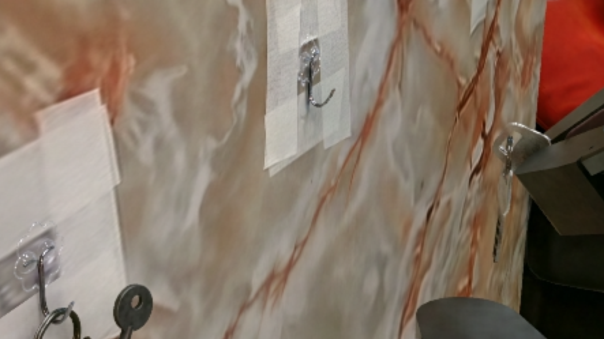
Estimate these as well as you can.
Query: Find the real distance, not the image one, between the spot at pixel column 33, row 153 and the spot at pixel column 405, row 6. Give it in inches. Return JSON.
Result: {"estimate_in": 13.6}
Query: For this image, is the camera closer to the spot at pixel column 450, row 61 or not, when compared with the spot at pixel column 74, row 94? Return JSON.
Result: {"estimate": false}
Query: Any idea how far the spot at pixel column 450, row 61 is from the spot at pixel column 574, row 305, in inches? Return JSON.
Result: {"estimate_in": 43.4}
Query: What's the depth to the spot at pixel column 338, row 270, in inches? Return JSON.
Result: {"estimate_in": 24.3}
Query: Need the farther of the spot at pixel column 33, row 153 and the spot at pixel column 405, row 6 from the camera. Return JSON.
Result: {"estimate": "spot at pixel column 405, row 6"}
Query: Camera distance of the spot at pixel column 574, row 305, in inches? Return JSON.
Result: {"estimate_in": 68.1}
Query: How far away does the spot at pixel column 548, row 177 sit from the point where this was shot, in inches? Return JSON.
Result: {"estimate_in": 16.1}
